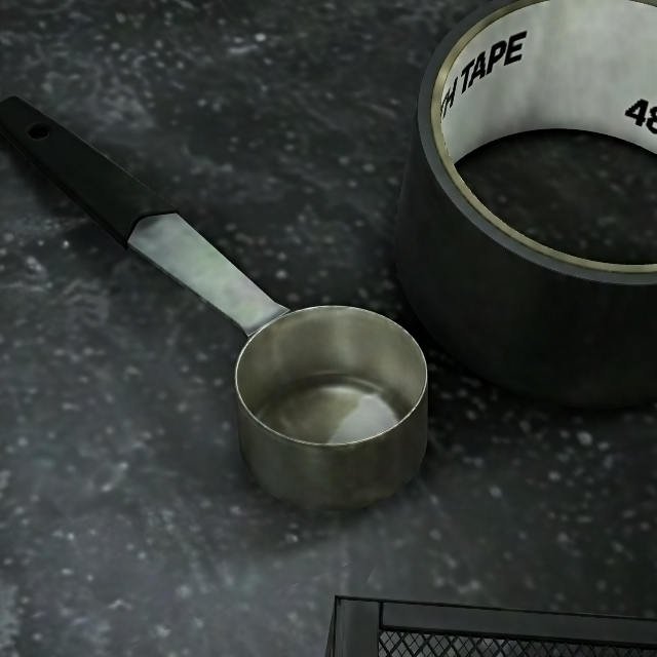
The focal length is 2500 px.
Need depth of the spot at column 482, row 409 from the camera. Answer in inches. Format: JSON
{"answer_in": 22.5}
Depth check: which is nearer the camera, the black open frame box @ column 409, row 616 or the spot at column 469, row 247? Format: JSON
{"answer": "black open frame box @ column 409, row 616"}
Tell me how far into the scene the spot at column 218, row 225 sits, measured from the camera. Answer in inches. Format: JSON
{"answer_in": 23.5}
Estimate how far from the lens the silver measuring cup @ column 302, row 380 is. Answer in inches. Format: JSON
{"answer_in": 22.4}
